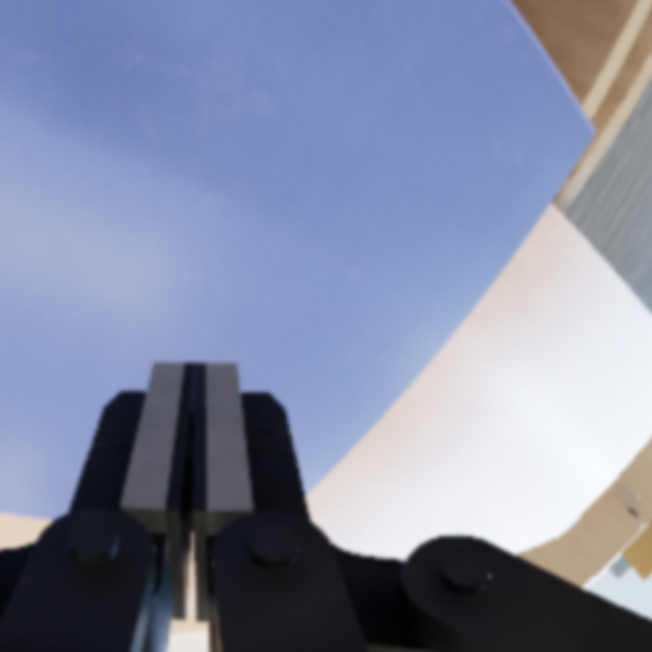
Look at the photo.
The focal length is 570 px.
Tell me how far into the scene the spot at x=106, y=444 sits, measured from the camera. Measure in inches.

approx. 2.9 inches

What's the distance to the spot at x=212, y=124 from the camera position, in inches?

approx. 4.9 inches

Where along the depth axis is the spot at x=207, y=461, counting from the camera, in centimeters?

approx. 6.8 centimeters

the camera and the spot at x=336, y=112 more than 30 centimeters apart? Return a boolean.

false

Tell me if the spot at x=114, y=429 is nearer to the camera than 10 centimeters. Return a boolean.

true

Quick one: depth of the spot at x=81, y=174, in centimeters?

approx. 11.5 centimeters

